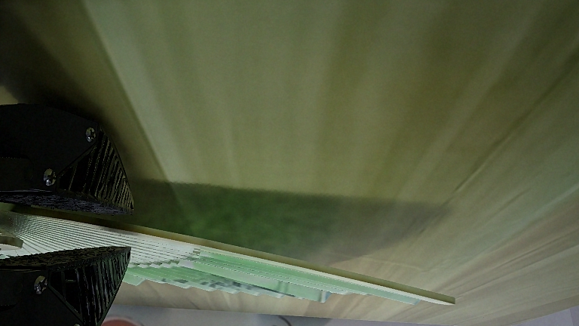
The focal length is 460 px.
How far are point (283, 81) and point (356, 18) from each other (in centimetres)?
3.2

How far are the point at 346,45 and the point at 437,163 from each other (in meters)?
0.076

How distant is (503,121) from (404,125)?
0.031m

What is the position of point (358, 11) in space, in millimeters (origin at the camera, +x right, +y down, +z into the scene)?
(16, -36, 109)

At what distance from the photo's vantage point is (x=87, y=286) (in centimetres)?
14.6

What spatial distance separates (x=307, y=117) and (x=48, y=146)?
77mm

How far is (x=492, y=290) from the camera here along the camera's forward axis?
1.165ft

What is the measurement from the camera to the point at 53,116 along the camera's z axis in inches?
5.09

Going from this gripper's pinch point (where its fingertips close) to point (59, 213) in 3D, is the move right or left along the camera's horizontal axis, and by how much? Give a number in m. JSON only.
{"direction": "left", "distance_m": 0.023}

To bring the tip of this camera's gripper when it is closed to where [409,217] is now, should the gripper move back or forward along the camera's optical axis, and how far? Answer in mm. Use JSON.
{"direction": "forward", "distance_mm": 31}

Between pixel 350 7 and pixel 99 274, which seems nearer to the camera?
pixel 350 7

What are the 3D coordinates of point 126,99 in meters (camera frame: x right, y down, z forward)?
(-0.052, -0.020, 0.148)

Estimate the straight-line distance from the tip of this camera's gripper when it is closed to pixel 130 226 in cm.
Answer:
1.0

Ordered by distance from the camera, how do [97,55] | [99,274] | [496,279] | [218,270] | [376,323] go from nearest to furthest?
[97,55]
[99,274]
[218,270]
[496,279]
[376,323]

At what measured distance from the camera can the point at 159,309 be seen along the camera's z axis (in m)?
0.522

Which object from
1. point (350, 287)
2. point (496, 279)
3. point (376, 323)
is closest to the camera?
point (350, 287)

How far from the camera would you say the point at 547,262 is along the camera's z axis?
0.282 meters

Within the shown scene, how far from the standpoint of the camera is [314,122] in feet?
0.506

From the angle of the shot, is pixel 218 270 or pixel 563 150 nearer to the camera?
pixel 563 150

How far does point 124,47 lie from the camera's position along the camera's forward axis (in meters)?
0.125

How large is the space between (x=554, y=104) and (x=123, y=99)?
13.4 cm

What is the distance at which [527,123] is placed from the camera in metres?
0.148

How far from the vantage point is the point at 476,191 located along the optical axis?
196mm

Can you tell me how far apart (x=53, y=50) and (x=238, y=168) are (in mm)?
82

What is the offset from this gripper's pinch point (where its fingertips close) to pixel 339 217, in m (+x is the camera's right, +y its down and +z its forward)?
(0.097, -0.001, 0.036)

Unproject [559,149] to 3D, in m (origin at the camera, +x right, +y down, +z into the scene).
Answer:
(0.095, -0.005, 0.161)

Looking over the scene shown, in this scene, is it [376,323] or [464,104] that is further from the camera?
[376,323]
